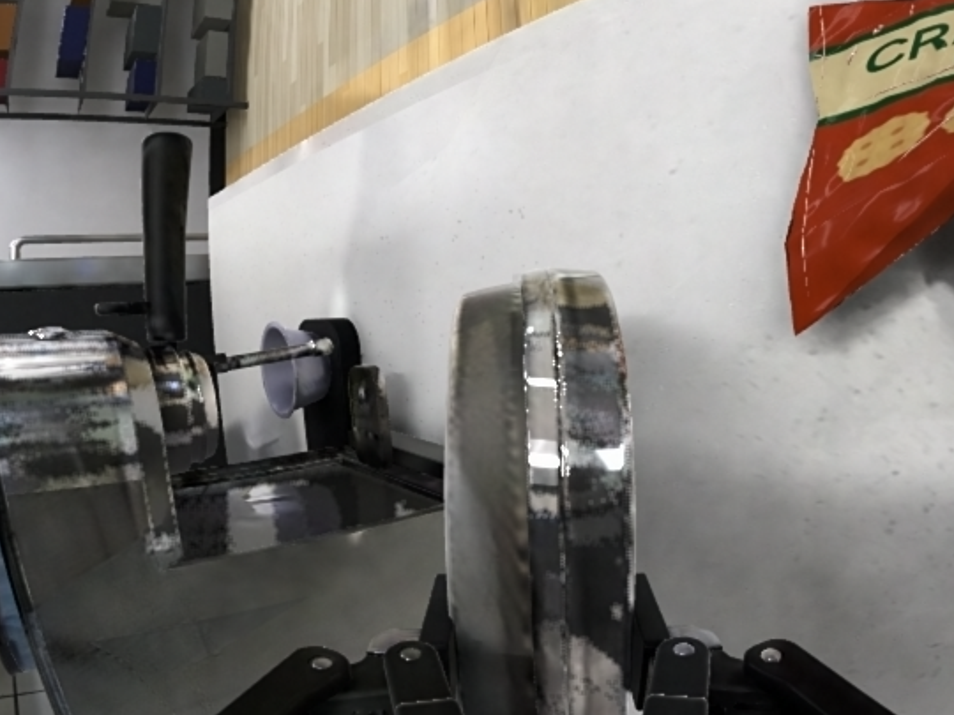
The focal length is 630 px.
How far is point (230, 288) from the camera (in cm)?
80.4
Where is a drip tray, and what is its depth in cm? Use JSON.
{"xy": [536, 465], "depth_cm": 13.3}
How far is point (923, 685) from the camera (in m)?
0.202
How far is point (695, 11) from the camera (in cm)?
28.6
